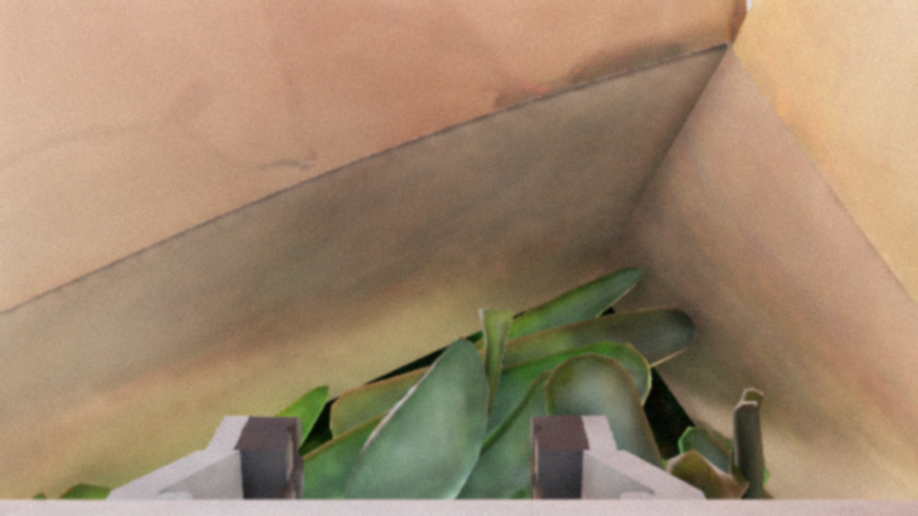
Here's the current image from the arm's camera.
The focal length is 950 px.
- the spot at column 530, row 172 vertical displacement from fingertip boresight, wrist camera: 49 millimeters up
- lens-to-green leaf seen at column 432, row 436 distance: 198 millimeters
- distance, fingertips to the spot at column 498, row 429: 25 millimeters
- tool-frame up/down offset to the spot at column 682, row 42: 78 millimeters up
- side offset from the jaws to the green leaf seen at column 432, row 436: 3 millimeters to the right
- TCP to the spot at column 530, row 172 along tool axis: 35 millimeters
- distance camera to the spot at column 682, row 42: 191 millimeters
